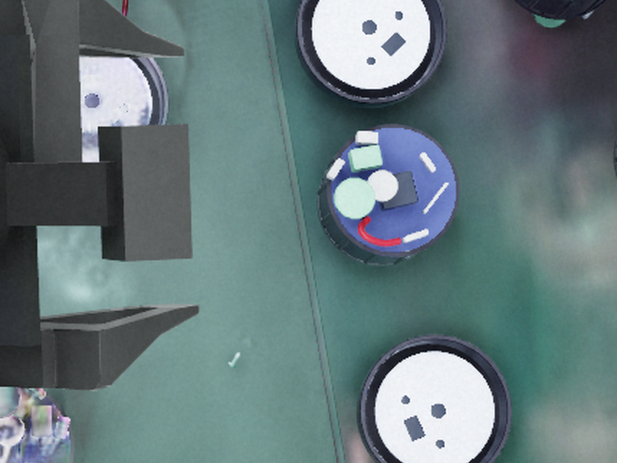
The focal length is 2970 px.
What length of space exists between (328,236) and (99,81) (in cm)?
12.1

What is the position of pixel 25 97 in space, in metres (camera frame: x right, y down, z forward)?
(-0.093, -0.044, 0.973)

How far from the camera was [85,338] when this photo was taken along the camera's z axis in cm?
99.8

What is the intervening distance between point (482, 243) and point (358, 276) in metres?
0.057

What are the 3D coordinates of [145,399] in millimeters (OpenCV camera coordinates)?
(-71, 73, 1297)

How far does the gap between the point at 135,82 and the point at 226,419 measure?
0.152 m

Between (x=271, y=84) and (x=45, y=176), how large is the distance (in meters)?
0.386

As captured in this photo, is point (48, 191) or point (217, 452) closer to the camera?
point (48, 191)

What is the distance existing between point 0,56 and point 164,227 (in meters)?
0.095

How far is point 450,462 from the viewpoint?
1292mm

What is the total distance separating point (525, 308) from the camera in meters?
1.320

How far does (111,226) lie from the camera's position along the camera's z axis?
93.2 centimetres

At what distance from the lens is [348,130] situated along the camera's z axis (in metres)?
1.321

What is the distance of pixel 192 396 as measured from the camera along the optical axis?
1299 millimetres

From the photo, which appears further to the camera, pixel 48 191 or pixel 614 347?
pixel 614 347

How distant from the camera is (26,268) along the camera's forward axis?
97.4cm

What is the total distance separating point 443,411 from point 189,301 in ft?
0.398

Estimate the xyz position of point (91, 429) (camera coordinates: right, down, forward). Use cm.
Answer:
(-9.4, 8.6, 129.3)

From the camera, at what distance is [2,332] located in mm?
983

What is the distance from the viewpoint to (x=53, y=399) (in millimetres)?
1245
